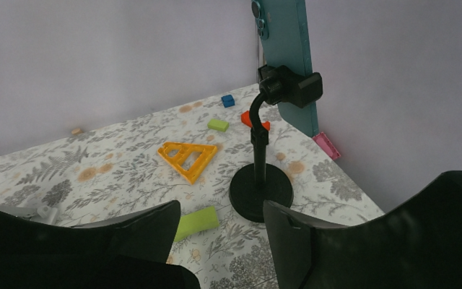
The off-center distance of the black phone holder at <253, 180> from the gripper centerline is 1.9 inches to the right.
For the fingertips to be even with the teal phone at <288, 15>, the arm must advance 3.3 inches.
The lateral correction needed for the green block at <207, 217> is to the left.
Given the surface at <304, 21> and the surface at <327, 214>, the closer one to the gripper is the surface at <304, 21>.
The surface at <424, 105> is located 10.4 inches from the end effector's fingertips.
Moving straight along its axis, the tool tip reaches the level of the black phone holder at <253, 180> after 5.8 inches.
